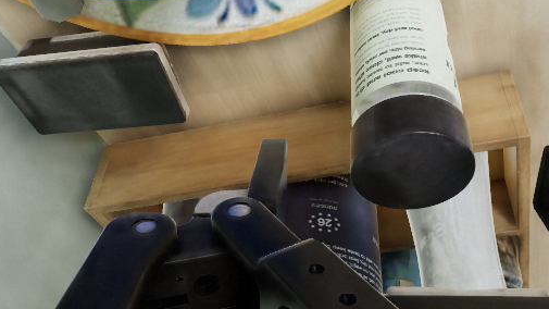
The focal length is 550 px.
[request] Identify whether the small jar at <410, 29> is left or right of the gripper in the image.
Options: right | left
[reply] right
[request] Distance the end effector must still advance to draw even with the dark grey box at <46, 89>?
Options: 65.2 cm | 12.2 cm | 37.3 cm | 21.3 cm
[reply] 12.2 cm
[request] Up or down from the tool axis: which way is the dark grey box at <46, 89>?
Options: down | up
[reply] down
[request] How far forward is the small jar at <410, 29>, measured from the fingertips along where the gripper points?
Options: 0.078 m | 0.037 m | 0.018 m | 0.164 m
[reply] 0.078 m
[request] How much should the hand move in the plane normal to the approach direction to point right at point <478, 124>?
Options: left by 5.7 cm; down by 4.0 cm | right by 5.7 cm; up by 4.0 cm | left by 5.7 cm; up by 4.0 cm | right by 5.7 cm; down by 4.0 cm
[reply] right by 5.7 cm; down by 4.0 cm
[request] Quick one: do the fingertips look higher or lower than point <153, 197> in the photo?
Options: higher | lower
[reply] higher
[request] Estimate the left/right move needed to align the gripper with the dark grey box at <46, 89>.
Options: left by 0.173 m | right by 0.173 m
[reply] left by 0.173 m
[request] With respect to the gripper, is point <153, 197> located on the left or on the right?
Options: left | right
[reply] left
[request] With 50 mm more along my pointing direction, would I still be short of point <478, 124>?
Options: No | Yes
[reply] Yes
